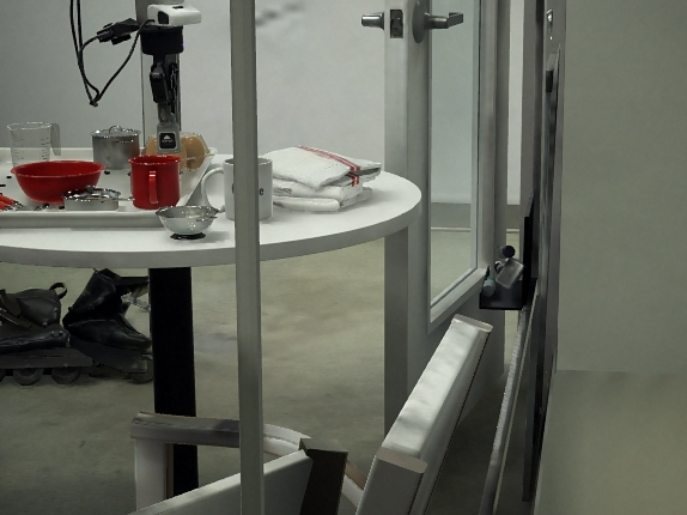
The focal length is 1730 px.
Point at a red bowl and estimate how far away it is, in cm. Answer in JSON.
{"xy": [53, 183], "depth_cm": 295.1}
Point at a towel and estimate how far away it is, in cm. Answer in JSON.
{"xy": [318, 173], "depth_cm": 295.4}
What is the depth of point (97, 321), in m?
4.52
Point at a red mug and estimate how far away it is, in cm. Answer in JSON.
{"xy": [162, 177], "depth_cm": 292.2}
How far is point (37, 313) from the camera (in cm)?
451.5
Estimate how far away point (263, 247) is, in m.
2.70
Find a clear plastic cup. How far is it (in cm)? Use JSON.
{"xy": [28, 150], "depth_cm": 327.9}
